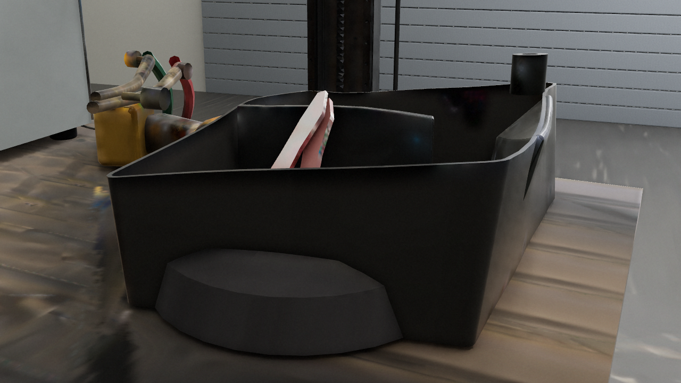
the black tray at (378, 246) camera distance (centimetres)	34.0
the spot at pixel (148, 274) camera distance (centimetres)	37.7
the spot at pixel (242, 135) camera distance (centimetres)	50.9
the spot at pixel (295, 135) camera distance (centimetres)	46.0
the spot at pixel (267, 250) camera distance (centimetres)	35.5
